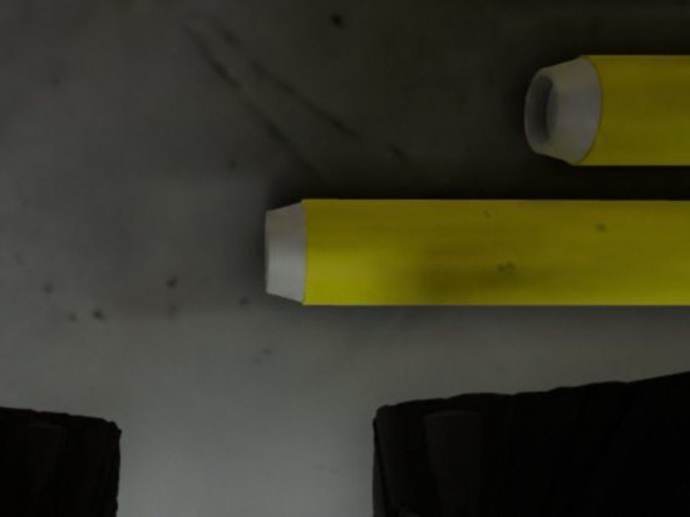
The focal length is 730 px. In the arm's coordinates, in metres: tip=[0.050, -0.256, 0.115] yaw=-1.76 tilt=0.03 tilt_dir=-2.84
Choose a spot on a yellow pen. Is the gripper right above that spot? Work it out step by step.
Yellow pen: pixel (624, 104)
Spot straight below the gripper: (241, 382)
Gap right in the picture ≈ 0.050 m
Gap up in the picture ≈ 0.042 m
Picture right, in the arm's axes = (cos(yaw), sin(yaw)) = (cos(-1.76), sin(-1.76)) = (-0.188, -0.982)
Picture up, in the arm's axes = (-sin(yaw), cos(yaw)) = (0.982, -0.188)
Move = gap right × picture right + gap up × picture up = 0.050 × (-0.188, -0.982) + 0.042 × (0.982, -0.188) = (0.032, -0.057) m
Goal = tip + move = (0.050, -0.256) + (0.032, -0.057) = (0.082, -0.313) m
Distance to move = √(0.032² + (-0.057)²) = 0.065 m
Lined up (within 0.02 m)? 0.065 ≥ 0.02, so no
